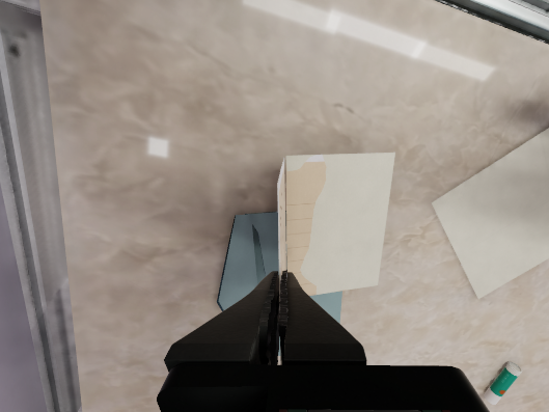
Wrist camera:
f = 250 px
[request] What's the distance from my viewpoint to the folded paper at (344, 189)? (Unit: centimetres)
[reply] 20.4 cm
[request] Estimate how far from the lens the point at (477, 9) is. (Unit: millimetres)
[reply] 214 mm
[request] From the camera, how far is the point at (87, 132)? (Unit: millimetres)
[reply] 233 mm
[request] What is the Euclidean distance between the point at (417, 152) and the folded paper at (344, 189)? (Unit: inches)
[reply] 4.4 in
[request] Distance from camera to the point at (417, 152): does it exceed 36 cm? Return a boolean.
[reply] false
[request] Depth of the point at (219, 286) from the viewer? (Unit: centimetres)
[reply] 30.1 cm
